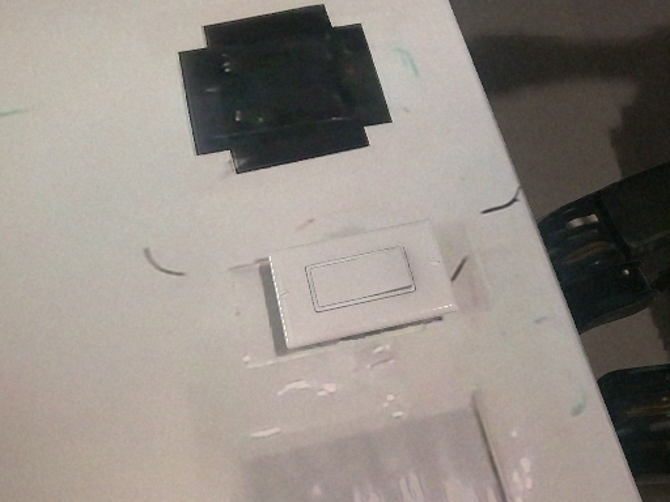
Prompt: Would you say the spot at pixel [140, 25] or the white switch rocker seen at [368, 268] is farther from the camera?
Response: spot at pixel [140, 25]

Prompt: i need the depth for the spot at pixel [668, 84]
Use centimeters.
Response: 146.0

Prompt: Is the spot at pixel [117, 344] more than 30 centimetres from where the picture was taken? Return a boolean.
Response: true

Prompt: Find the difference in distance from the camera, the spot at pixel [546, 183] versus the spot at pixel [581, 445]. Use centimeters.
Response: 94.6

Prompt: Looking at this photo, what's the depth of the spot at pixel [313, 493] (centimeters)?
Response: 40.5

Prompt: what is distance of the spot at pixel [216, 181] to the camera
Use centimeters.
Response: 49.6

Prompt: How distant is the white switch rocker seen at [368, 268] from the spot at pixel [581, 445] (centimeters)?
Response: 16.9

